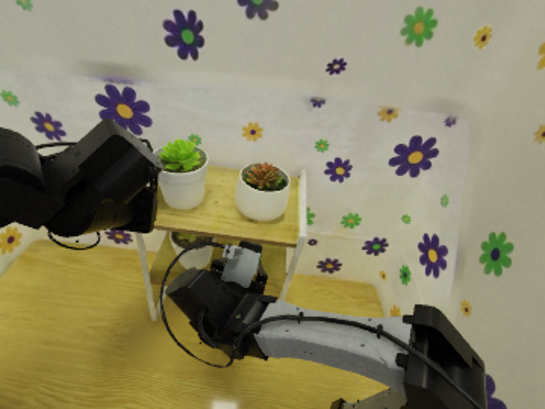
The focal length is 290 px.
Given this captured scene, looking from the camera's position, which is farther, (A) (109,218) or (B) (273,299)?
(B) (273,299)

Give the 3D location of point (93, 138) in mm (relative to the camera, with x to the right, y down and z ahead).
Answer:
(-177, -63, 291)

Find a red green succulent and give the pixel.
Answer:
[256,179]

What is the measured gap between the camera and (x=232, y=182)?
607 millimetres

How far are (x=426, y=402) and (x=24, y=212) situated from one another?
1.281 feet

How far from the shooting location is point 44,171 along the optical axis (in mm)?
300

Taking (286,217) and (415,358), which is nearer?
(415,358)

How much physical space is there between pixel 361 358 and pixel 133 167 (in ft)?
1.00

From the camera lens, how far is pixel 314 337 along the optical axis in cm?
32.0

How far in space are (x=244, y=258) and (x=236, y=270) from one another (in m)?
0.03

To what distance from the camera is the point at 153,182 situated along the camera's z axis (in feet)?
1.04

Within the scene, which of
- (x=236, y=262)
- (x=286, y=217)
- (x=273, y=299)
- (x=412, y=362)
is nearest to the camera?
(x=412, y=362)

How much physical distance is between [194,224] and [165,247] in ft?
0.67

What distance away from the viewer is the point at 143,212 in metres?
0.41

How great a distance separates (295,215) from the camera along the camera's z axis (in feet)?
1.84

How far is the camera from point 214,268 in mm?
537

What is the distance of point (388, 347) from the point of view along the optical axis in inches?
10.91

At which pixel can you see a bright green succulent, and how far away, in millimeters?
[188, 179], 473 millimeters

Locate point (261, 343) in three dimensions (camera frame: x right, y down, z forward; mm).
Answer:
(-15, 178, 356)
